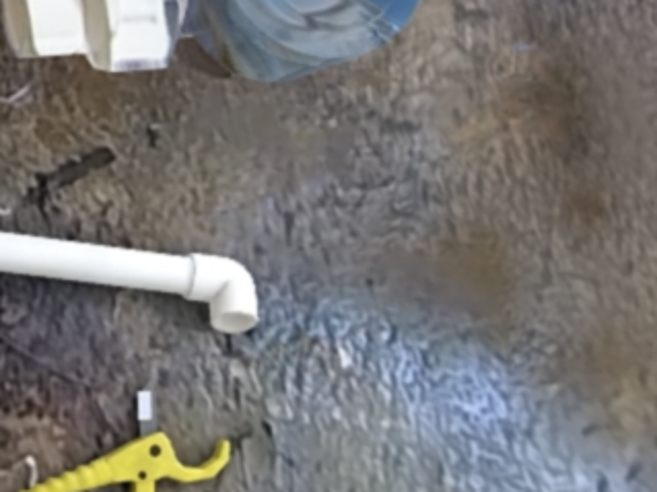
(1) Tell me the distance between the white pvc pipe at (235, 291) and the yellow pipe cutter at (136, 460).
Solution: Close to 15.0 centimeters.
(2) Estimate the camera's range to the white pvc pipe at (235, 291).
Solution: I'd estimate 89.1 centimeters.
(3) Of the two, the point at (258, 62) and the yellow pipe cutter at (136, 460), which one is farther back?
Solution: the yellow pipe cutter at (136, 460)
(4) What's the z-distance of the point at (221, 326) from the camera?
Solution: Around 90.6 centimeters.
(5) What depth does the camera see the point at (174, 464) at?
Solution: The depth is 89.1 centimeters.
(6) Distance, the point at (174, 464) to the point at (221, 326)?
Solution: They're about 11.3 centimeters apart.
